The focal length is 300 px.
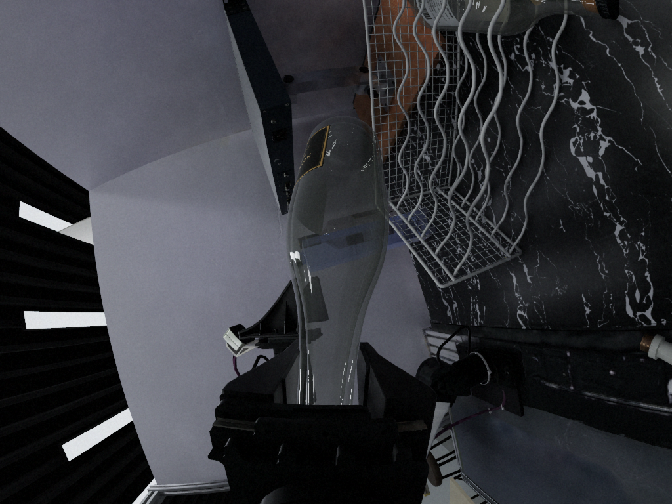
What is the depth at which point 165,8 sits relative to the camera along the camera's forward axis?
0.345 meters

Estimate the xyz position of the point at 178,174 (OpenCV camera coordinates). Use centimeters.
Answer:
(-48.8, -24.1, 81.2)

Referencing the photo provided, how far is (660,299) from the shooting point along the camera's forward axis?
16.0 centimetres

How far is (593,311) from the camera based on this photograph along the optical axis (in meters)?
0.254

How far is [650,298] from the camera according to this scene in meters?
0.174

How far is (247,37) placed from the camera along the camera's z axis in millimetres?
360

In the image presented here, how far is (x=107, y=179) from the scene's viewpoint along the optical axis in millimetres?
760

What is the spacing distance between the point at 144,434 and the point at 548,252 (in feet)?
3.639

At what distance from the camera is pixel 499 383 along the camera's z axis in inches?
18.08

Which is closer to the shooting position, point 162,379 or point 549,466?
point 549,466

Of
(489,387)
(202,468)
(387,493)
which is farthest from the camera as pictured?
(202,468)

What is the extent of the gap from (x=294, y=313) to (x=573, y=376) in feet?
1.356

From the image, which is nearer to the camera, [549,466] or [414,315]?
[549,466]

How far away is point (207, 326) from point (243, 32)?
724 millimetres

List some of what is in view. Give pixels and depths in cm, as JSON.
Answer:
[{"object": "clear empty wine bottle", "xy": [350, 237], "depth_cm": 18.0}, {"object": "white wire rack", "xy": [503, 81], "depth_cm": 20.1}]

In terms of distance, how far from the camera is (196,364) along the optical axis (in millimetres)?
745

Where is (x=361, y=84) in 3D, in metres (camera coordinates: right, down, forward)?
(0.053, -0.355, 0.558)

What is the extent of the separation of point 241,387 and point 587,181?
35.6 centimetres
